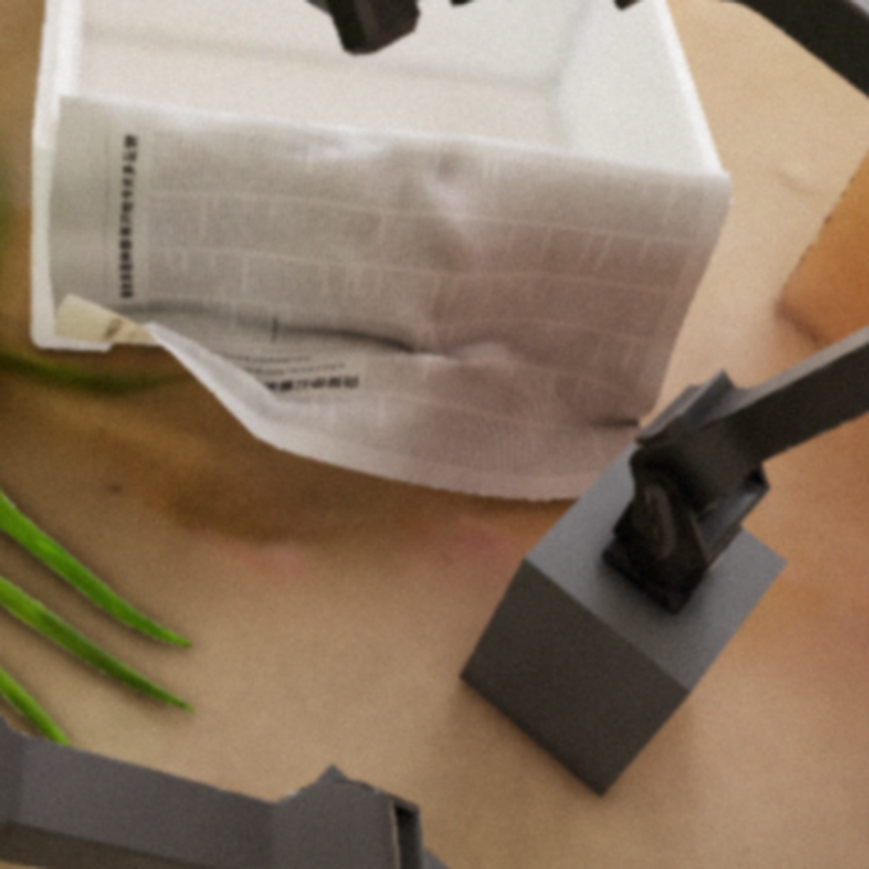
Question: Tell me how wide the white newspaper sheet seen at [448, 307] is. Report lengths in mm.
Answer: about 259mm

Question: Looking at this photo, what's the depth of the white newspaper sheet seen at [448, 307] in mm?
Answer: about 1087mm

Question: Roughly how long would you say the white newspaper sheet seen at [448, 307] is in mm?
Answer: about 529mm

